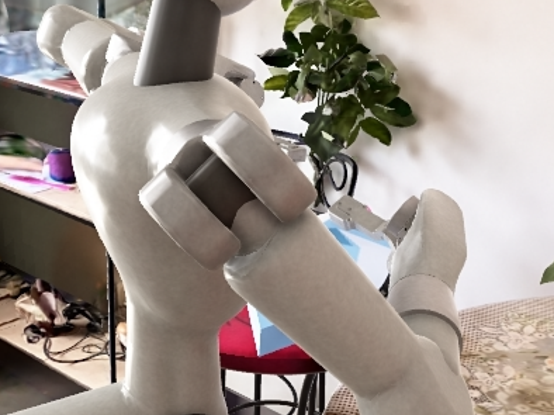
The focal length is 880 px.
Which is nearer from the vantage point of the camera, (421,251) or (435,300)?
(435,300)

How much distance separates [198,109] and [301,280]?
0.201 meters

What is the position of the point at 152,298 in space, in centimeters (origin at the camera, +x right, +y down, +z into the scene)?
(-13.4, 9.8, 94.4)

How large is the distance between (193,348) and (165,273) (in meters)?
0.152

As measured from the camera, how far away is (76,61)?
1.235 meters

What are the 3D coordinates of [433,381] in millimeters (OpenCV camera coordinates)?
(148, 165, 830)

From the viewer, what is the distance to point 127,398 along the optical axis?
1.051 meters

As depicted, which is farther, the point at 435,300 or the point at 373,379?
the point at 435,300

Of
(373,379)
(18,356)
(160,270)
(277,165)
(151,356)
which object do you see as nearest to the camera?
(277,165)

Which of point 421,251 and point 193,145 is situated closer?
point 193,145

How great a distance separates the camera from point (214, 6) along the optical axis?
0.913 meters

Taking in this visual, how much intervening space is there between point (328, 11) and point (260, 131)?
51.66 inches

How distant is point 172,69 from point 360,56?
1.034m

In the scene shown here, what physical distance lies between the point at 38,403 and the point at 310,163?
116.9 centimetres

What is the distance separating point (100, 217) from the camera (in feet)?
2.968

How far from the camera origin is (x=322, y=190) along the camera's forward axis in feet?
6.874

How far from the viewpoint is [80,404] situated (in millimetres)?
1051

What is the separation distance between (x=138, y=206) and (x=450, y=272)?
38.8cm

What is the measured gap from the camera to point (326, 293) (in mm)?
774

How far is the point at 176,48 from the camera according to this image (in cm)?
90.9

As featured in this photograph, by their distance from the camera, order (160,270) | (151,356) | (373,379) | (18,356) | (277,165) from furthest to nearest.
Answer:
(18,356)
(151,356)
(160,270)
(373,379)
(277,165)

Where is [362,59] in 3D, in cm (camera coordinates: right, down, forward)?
(18.0, -31.3, 188.9)

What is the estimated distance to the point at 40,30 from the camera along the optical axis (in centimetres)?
137.9
